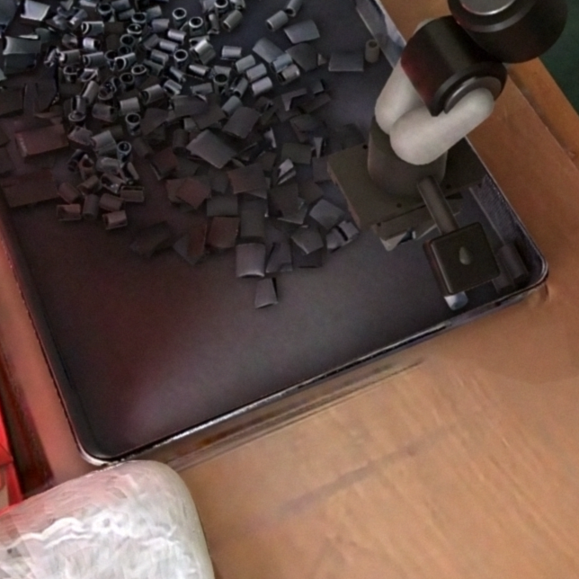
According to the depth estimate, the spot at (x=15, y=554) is 85.7 centimeters from the camera.
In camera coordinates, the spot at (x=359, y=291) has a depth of 100.3 centimeters.
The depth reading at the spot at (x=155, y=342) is 98.4 centimeters.
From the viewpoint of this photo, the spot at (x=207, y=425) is 92.1 centimeters away.
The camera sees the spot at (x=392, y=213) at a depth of 87.1 centimeters.
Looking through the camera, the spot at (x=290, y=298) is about 100.1 centimeters away.
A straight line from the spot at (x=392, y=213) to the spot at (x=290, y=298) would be 16.1 centimeters long.
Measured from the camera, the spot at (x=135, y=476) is 89.6 centimeters away.
